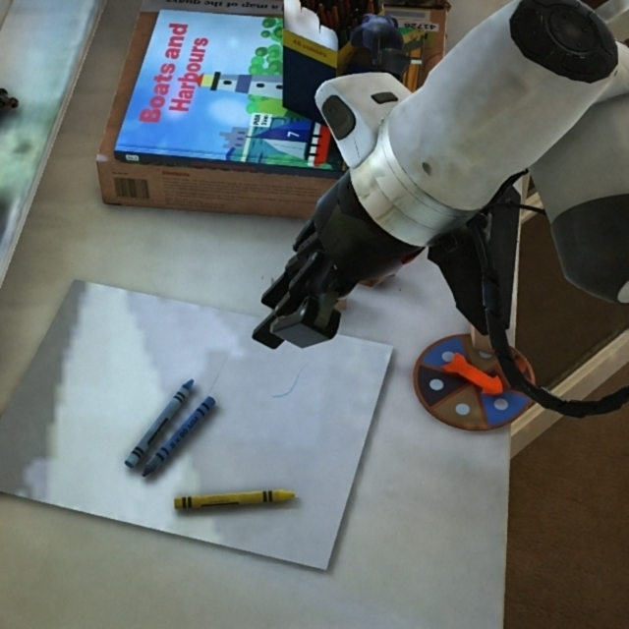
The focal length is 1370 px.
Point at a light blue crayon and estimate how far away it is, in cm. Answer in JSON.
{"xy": [174, 405], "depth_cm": 107.1}
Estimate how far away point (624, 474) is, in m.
2.35
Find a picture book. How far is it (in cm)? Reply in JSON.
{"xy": [228, 110], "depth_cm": 121.7}
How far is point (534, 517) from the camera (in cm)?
228.7
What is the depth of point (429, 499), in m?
1.03
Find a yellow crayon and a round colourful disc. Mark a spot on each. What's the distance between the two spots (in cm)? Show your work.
Yellow crayon: pixel (186, 504), depth ≈ 101.3 cm
Round colourful disc: pixel (477, 384), depth ≈ 108.6 cm
Difference in the image plane ≈ 24.0 cm
Depth difference = 108.6 - 101.3 = 7.3 cm
Total distance = √(difference in the image plane² + depth difference²) = √(24.0² + 7.3²) = 25.1 cm
